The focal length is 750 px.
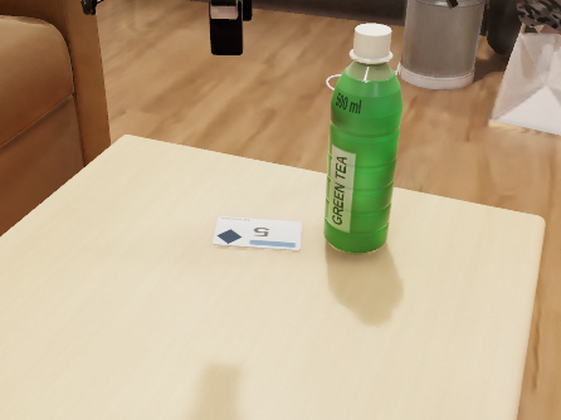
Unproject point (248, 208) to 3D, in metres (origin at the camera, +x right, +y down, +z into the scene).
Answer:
(-0.034, -0.002, 0.779)

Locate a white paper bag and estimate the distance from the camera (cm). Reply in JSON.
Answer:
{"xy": [544, 101], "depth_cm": 188.9}

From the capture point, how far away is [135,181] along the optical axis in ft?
2.690

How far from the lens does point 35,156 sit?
4.162ft

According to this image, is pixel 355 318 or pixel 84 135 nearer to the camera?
pixel 355 318

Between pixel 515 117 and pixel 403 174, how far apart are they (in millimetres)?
414

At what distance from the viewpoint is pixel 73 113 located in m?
1.352

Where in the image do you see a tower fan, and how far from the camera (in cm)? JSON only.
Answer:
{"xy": [457, 28], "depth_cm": 202.5}

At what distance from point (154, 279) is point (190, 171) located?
19.7cm

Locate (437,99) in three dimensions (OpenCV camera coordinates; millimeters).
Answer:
(430, -303, 2067)

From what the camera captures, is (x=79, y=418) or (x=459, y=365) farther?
(x=459, y=365)

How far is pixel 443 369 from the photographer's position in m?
0.589

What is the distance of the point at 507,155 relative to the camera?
71.14 inches

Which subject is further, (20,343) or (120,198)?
(120,198)

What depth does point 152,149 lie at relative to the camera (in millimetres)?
884

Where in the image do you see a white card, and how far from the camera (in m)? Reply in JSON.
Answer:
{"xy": [257, 230], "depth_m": 0.740}

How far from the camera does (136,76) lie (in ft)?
7.169

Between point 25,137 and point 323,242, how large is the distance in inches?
27.69

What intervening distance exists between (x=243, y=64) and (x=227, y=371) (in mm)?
1779

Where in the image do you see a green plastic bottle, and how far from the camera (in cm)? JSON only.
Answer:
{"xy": [369, 107], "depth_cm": 62.3}

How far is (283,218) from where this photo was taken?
2.506ft
